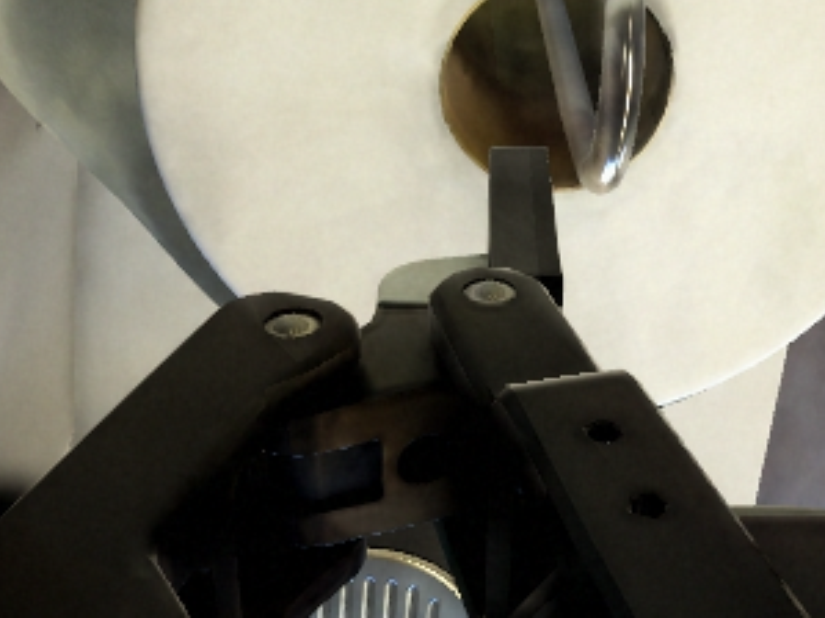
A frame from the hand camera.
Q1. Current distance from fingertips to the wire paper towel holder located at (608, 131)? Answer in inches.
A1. ~1.2 inches

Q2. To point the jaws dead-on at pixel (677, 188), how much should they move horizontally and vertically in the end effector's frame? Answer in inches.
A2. 0.3 inches right, 0.9 inches down

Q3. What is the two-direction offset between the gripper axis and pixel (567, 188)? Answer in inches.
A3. 0.5 inches left, 0.9 inches down

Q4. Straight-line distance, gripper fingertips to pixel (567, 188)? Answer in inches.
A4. ~2.5 inches

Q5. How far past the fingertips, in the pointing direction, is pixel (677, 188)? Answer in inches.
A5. ~2.3 inches

